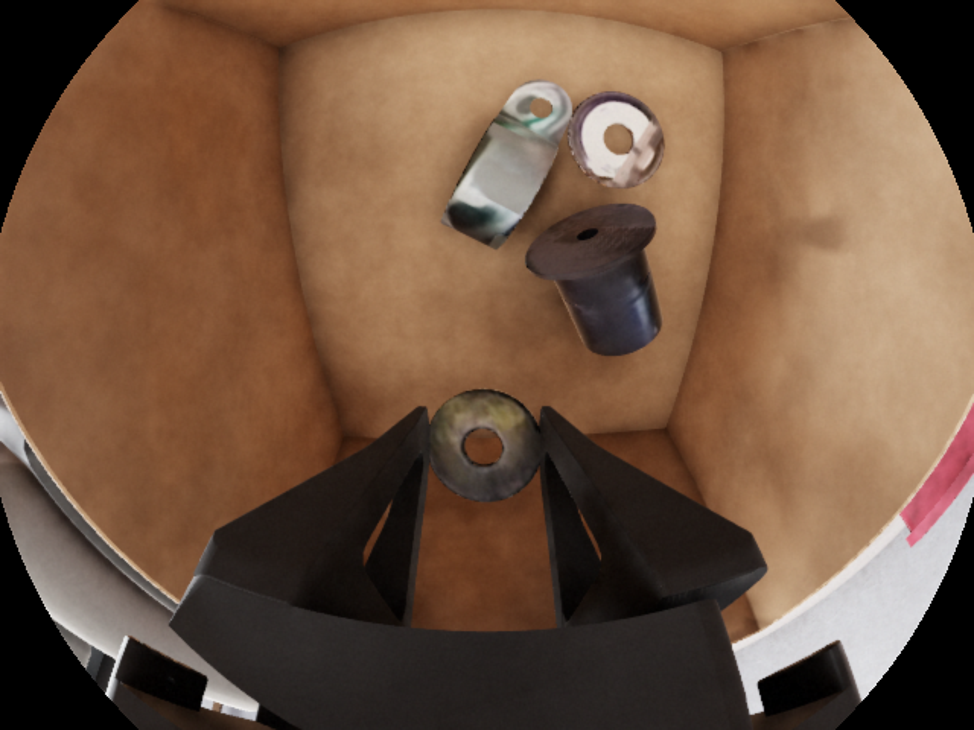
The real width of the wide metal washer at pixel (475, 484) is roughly 0.035 metres.
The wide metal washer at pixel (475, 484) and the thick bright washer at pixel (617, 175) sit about 0.125 metres from each other.
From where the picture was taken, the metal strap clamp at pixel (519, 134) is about 0.102 metres away.
